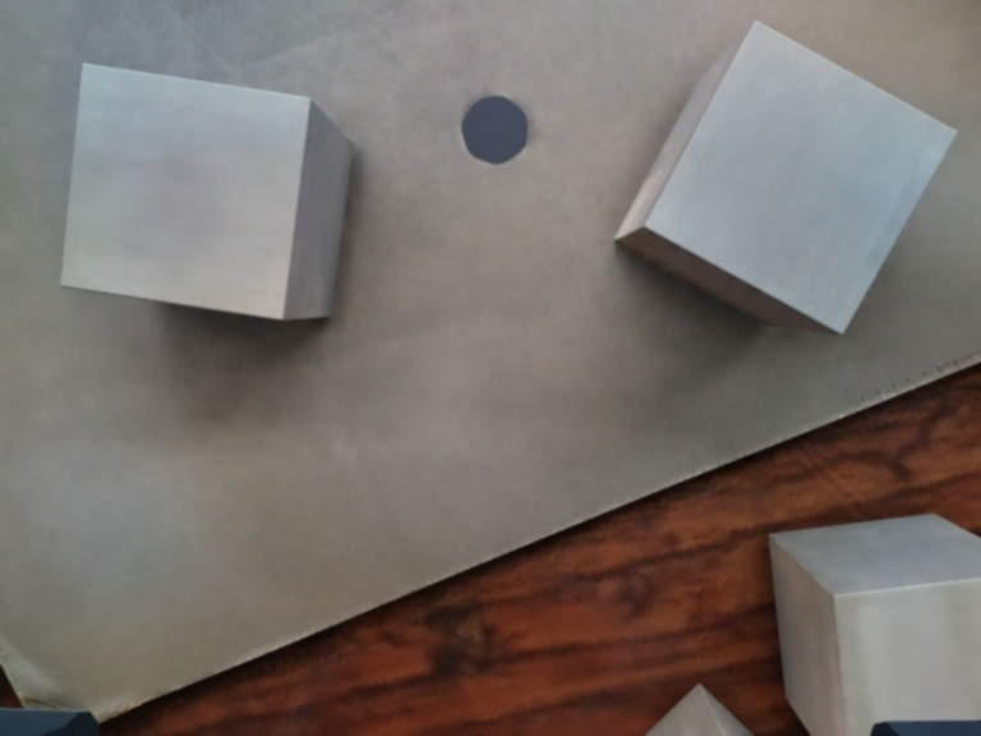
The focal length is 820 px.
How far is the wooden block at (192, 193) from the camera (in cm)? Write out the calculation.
Real size: about 7.7 cm
Opposite edges: (71, 175), (343, 216)
Apparent size = sqrt((343 - 71)^2 + (216 - 175)^2) = 275 px
Distance = focal length * real size / apparent size = 820 * 7.7 / 275 = 23.0 cm
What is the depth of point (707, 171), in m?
0.209
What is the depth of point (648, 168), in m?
0.269
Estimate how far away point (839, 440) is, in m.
0.283
